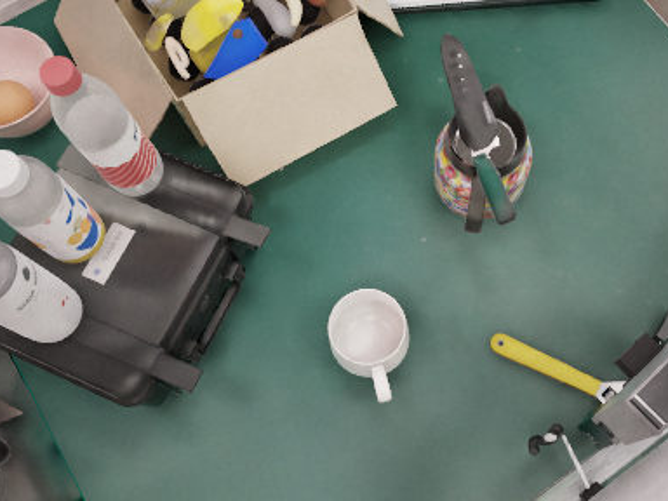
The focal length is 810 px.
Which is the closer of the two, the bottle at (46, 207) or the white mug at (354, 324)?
the bottle
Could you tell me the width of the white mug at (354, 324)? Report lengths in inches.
3.8 inches
